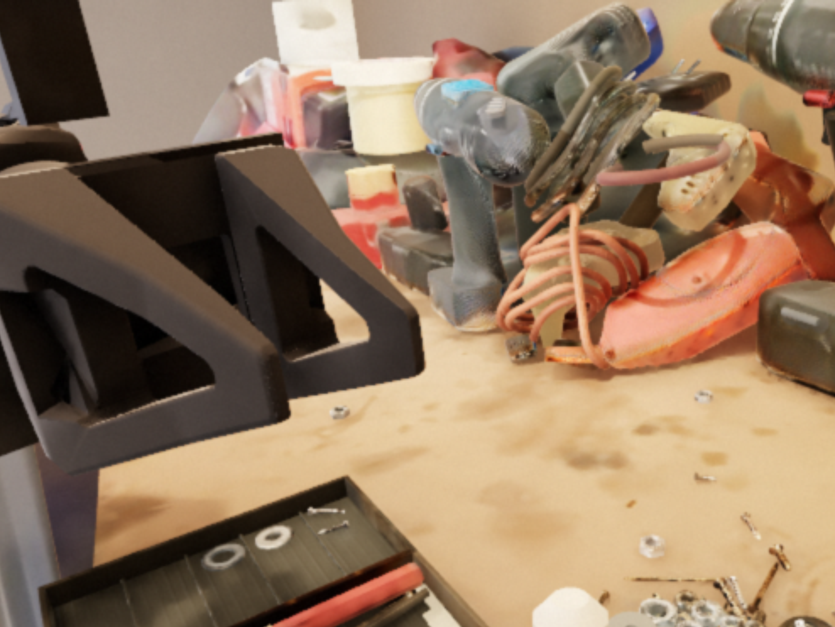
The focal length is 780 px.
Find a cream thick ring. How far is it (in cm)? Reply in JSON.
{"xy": [343, 76], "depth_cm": 86.2}
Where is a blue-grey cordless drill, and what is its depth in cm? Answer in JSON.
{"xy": [467, 112], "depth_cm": 58.7}
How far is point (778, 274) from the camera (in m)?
0.564
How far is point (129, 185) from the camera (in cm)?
18.1
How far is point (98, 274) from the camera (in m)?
0.147
